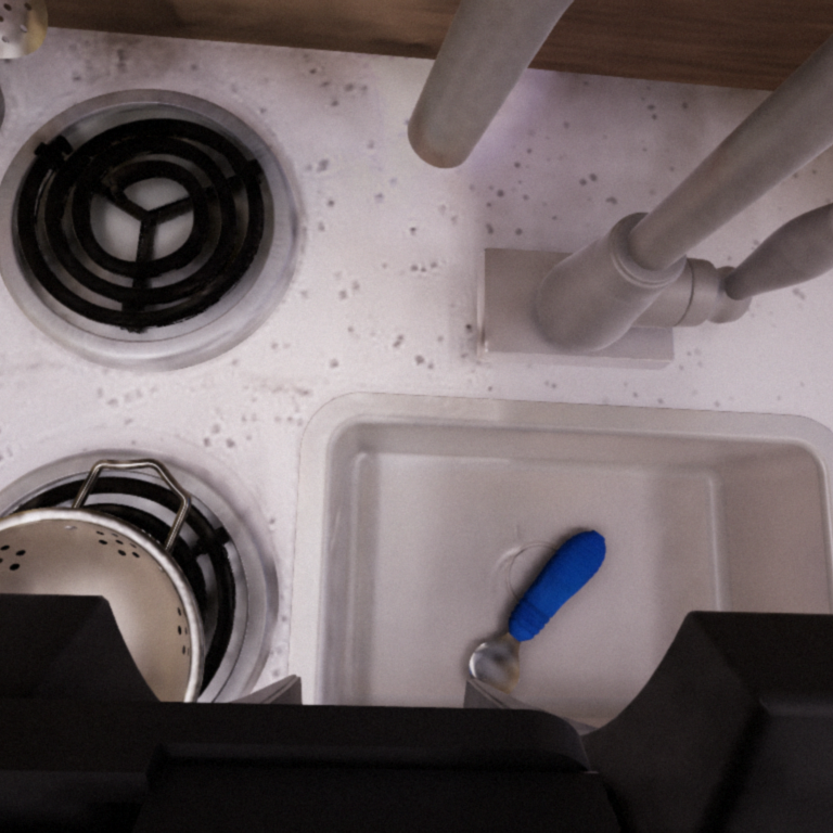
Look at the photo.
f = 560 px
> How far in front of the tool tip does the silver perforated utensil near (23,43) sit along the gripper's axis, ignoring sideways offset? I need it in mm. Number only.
139
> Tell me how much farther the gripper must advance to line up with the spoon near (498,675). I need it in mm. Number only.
110
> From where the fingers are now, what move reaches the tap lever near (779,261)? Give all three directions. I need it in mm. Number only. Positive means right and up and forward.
[+136, +99, +91]
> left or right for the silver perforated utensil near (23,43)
left
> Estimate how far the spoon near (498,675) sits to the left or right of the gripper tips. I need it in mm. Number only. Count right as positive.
+59
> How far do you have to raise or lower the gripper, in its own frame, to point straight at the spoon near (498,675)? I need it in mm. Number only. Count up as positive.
-121
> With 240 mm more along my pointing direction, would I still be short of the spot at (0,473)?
no
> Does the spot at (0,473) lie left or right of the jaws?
left
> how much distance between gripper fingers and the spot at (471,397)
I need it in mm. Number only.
143
